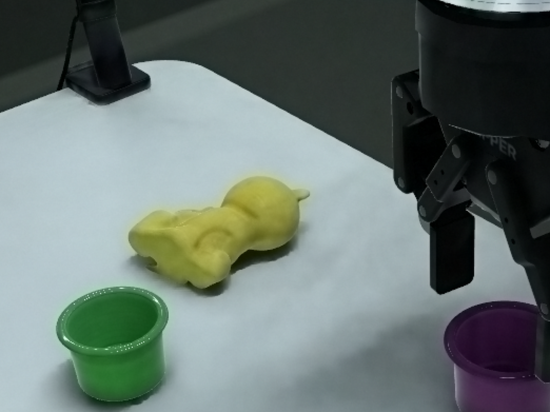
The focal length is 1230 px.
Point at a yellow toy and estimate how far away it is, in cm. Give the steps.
Position in the image: (246, 217)
Endpoints: (154, 258), (299, 206)
Apparent size = √((299 - 154)² + (258 - 206)²) = 154 px
Actual size ≈ 8.7 cm
Depth = focal length × actual size / apparent size = 1230 × 8.7 / 154 = 69.5 cm
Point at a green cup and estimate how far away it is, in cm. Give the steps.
Position in the image: (135, 364)
Endpoints: (112, 287), (112, 401)
Apparent size = 401 - 287 = 114 px
Actual size ≈ 5.9 cm
Depth = focal length × actual size / apparent size = 1230 × 5.9 / 114 = 63.7 cm
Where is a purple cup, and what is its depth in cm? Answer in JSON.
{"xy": [489, 400], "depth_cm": 56.4}
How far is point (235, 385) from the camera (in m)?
0.617
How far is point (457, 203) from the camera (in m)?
0.562
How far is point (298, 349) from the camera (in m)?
0.638
